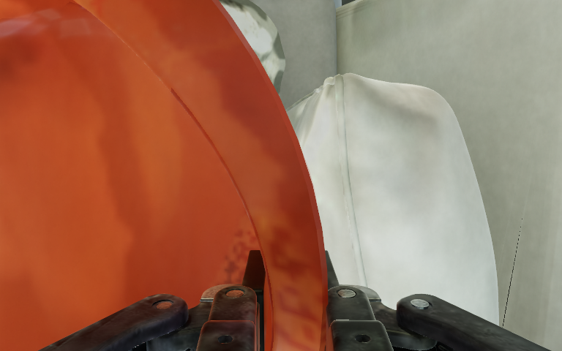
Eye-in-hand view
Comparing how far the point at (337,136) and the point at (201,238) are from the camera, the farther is the point at (337,136).
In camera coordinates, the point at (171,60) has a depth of 11.5 cm.
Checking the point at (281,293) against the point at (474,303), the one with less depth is the point at (281,293).
